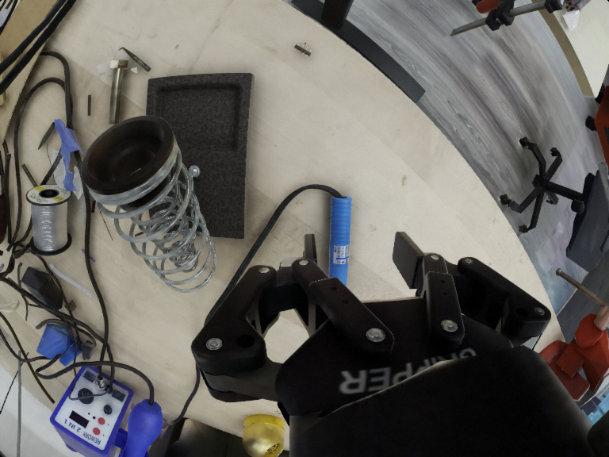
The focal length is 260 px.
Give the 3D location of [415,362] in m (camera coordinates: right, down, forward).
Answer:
(0.033, 0.040, 0.065)

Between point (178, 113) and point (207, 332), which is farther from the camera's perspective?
point (178, 113)

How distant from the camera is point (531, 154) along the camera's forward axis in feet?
3.636

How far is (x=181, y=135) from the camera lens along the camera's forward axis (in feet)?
0.574

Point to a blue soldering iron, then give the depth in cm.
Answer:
(345, 209), 19.6 cm

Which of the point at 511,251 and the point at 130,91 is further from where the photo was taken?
the point at 511,251

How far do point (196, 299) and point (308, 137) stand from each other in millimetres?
186

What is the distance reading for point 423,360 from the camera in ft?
0.217

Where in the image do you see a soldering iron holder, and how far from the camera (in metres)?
(183, 166), 0.115 metres

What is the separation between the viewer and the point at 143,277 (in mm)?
231

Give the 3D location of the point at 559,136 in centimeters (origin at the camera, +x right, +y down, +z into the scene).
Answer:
(168.4, -61.0, 105.9)

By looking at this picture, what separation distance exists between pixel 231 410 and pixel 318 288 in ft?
1.183

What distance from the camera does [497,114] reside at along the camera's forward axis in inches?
40.61

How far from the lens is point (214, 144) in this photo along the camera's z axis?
0.589ft

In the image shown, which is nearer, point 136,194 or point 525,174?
point 136,194

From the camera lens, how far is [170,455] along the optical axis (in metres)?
0.256

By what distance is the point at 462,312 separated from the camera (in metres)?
0.115

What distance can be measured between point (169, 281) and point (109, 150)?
9.0 cm

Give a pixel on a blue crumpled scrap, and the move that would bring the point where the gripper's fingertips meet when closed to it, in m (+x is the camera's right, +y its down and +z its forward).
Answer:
(65, 136), offset (-0.245, -0.093, -0.018)

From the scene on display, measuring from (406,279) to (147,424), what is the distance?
0.351 meters

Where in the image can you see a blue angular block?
(51, 345)
